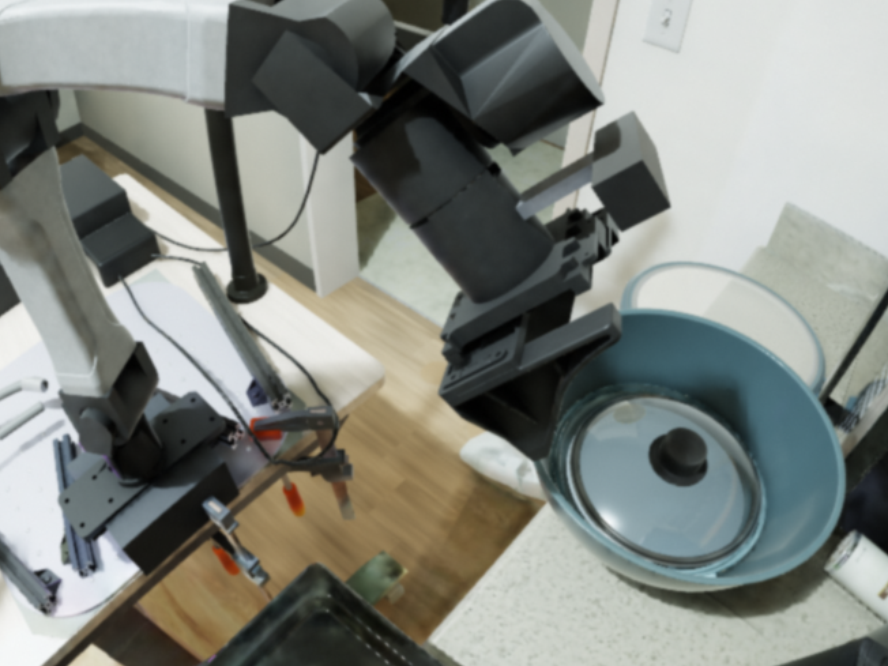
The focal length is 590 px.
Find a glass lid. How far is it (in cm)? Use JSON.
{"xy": [680, 459], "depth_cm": 49.7}
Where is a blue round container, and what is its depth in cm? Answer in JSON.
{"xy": [589, 403], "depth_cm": 57.9}
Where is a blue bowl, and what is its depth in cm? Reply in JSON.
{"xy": [787, 417], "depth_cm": 55.2}
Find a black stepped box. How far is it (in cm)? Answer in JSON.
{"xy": [125, 247], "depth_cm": 76.0}
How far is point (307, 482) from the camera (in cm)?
149.8
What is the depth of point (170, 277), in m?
0.801
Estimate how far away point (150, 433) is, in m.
0.489
